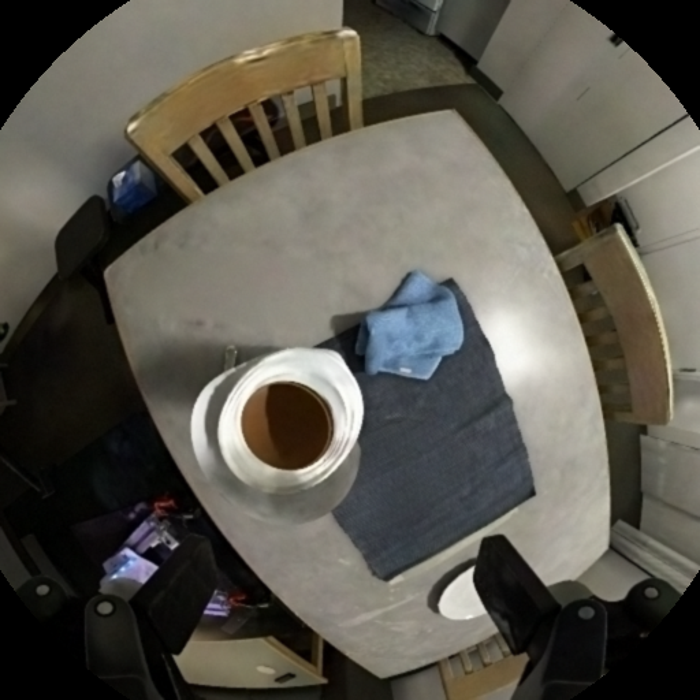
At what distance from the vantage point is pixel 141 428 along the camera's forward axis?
1.340ft

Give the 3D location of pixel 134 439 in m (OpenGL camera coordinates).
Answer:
(-0.402, -0.167, -0.407)

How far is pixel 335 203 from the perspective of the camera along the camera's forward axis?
0.40m

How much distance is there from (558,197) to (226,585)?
86.65 inches

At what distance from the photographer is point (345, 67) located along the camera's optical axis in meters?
0.33

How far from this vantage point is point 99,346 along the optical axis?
1098mm

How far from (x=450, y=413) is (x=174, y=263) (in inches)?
19.44

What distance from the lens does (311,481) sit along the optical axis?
0.375ft

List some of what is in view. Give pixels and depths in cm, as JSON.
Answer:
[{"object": "white paper towel roll", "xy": [270, 417], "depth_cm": 16.0}, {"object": "chair", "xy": [637, 324], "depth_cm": 33.8}, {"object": "blue cloth", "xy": [425, 304], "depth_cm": 35.8}]

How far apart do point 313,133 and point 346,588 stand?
172.3 cm

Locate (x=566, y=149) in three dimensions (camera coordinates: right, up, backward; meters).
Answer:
(1.231, 1.138, -0.992)

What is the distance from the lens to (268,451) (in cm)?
12.7

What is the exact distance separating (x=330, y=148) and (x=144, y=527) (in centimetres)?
74.6

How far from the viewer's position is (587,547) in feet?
1.40

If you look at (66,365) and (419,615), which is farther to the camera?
(66,365)

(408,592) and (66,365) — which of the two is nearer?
(408,592)

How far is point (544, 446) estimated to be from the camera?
41.5 centimetres

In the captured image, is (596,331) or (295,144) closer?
(295,144)
